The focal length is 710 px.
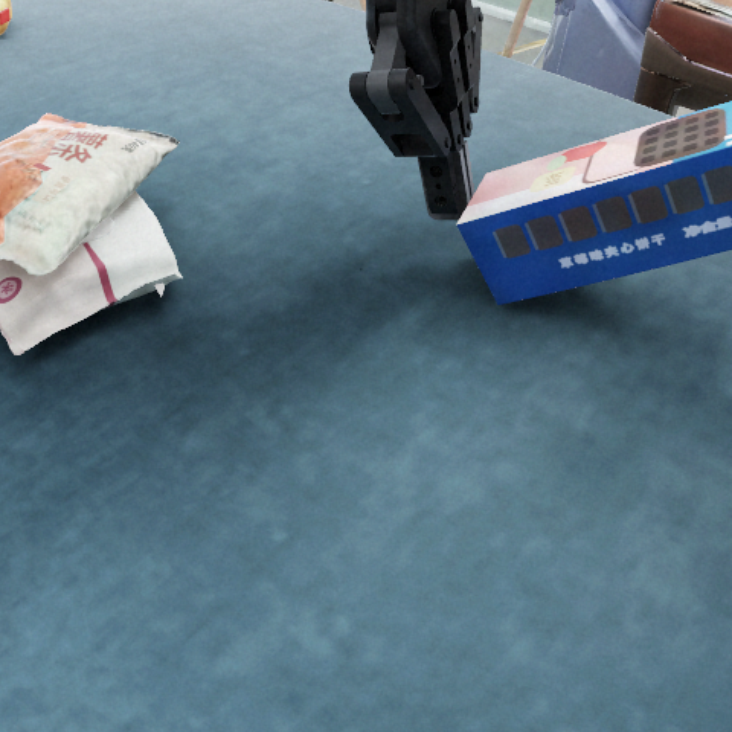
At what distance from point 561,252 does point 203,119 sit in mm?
295

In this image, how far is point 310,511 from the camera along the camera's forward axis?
25.4 cm

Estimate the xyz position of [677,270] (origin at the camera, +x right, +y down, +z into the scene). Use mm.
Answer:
(175, -50, 369)

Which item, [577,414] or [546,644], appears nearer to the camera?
[546,644]

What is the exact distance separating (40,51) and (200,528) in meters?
0.54

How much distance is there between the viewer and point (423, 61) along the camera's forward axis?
27.3 centimetres

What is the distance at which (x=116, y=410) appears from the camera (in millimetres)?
282

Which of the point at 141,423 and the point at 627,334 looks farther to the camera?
the point at 627,334

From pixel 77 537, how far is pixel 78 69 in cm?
45.9

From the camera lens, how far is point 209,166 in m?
0.43

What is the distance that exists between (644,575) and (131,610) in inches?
6.86

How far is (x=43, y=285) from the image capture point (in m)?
0.30

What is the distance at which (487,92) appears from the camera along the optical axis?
543mm

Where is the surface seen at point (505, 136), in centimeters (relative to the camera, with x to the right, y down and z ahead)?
(10.0, -16.5, 48.2)

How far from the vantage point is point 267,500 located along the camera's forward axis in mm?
256

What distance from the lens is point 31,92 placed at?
1.659 ft

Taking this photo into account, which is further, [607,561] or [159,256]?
[159,256]

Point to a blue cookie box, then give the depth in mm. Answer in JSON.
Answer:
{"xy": [555, 223], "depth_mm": 301}
